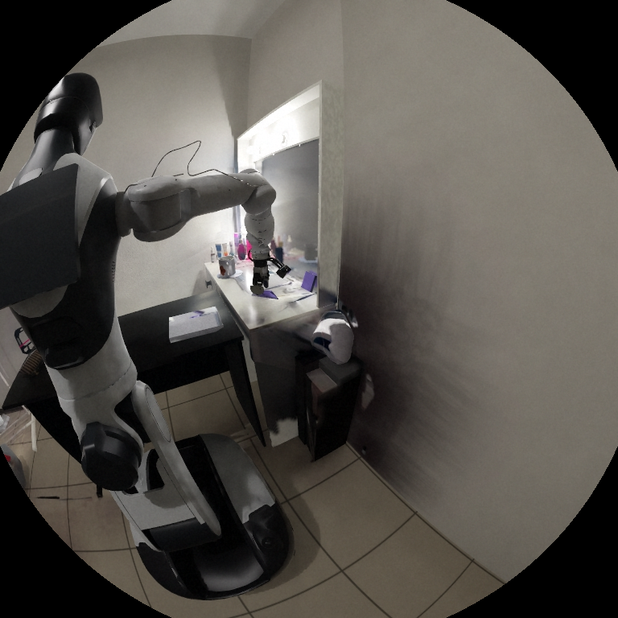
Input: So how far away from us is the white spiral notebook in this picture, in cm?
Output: 80.7 centimeters.
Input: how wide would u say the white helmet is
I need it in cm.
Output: 15.3 centimeters.
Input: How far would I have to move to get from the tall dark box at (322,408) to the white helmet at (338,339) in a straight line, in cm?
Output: 28.4 centimeters.
